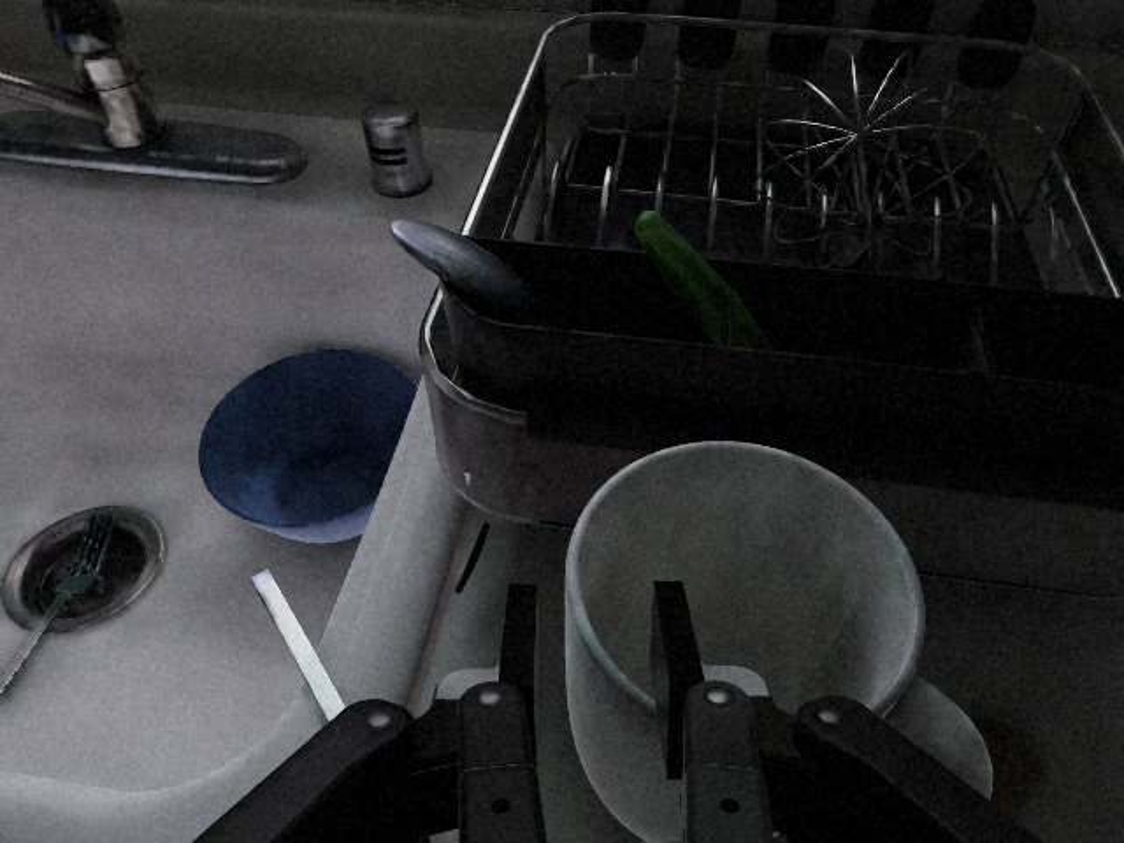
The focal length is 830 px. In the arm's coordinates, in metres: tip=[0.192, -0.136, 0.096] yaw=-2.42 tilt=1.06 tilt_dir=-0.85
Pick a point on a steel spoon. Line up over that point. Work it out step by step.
Steel spoon: pixel (418, 237)
Spot straight below the gripper: (581, 841)
Offset right in the image ≈ -0.058 m
Offset up in the image ≈ 0.149 m
Image right, in the arm's axes = (cos(yaw), sin(yaw)) = (cos(-2.42), sin(-2.42)) = (-0.751, -0.661)
Image up, in the arm's axes = (-sin(yaw), cos(yaw)) = (0.661, -0.751)
Move = offset right × image right + offset up × image up = -0.058 × (-0.751, -0.661) + 0.149 × (0.661, -0.751) = (0.142, -0.074) m
Goal = tip + move = (0.192, -0.136) + (0.142, -0.074) = (0.334, -0.210) m
Distance to move = √(0.142² + (-0.074)²) = 0.160 m
Lined up to begin with (within 0.02 m)? 0.160 ≥ 0.02, so no
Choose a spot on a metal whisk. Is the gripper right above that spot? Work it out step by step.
Metal whisk: pixel (859, 234)
Spot straight below the gripper: (581, 841)
Offset right in the image ≈ 0.132 m
Offset up in the image ≈ 0.234 m
Image right, in the arm's axes = (cos(yaw), sin(yaw)) = (cos(-2.42), sin(-2.42)) = (-0.751, -0.661)
Image up, in the arm's axes = (-sin(yaw), cos(yaw)) = (0.661, -0.751)
Move = offset right × image right + offset up × image up = 0.132 × (-0.751, -0.661) + 0.234 × (0.661, -0.751) = (0.056, -0.263) m
Goal = tip + move = (0.192, -0.136) + (0.056, -0.263) = (0.248, -0.399) m
Distance to move = √(0.056² + (-0.263)²) = 0.269 m
Lined up (within 0.02 m)? 0.269 ≥ 0.02, so no
